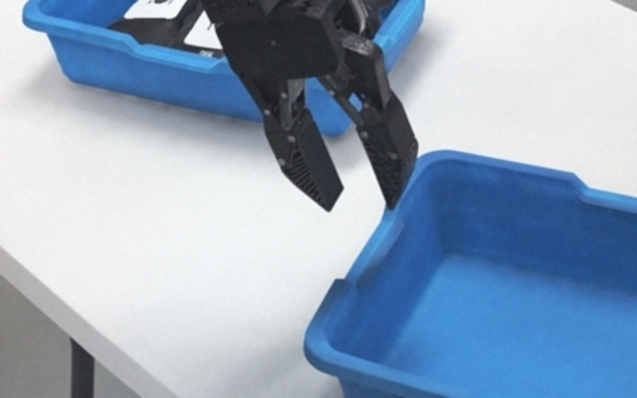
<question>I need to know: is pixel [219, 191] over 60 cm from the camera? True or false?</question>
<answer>true</answer>
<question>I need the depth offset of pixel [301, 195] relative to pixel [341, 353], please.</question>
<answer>26.1 cm</answer>
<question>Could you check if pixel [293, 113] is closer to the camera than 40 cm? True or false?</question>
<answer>false</answer>
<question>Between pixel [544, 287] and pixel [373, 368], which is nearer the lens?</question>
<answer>pixel [373, 368]</answer>
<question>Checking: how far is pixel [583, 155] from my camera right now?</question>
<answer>126.9 cm</answer>
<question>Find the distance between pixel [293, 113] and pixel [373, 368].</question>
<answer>18.3 cm</answer>
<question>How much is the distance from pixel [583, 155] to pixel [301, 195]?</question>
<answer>23.0 cm</answer>
